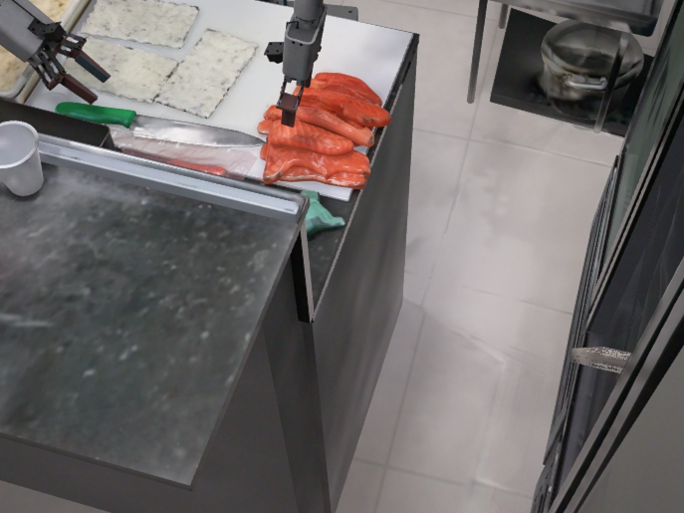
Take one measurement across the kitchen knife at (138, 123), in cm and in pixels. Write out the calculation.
Actual size: about 34.5 cm
Edges: (54, 107), (252, 146)
Size in pixels = sqrt((252 - 54)^2 + (146 - 107)^2) = 202 px
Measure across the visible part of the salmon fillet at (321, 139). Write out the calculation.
Actual size: about 14.2 cm
Edges: (269, 130), (354, 146)
Size in pixels = sqrt((354 - 269)^2 + (146 - 130)^2) = 86 px
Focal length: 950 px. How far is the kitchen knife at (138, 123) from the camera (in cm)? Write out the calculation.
Depth = focal length * actual size / size in pixels = 950 * 34.5 / 202 = 162.3 cm
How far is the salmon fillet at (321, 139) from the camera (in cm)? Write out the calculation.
Depth = focal length * actual size / size in pixels = 950 * 14.2 / 86 = 156.9 cm
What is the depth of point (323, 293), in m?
1.46
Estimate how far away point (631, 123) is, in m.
2.20
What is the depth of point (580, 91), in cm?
280.1
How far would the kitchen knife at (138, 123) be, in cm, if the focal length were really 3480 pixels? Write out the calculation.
Depth = focal length * actual size / size in pixels = 3480 * 34.5 / 202 = 594.4 cm
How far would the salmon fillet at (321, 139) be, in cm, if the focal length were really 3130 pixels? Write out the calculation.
Depth = focal length * actual size / size in pixels = 3130 * 14.2 / 86 = 516.8 cm
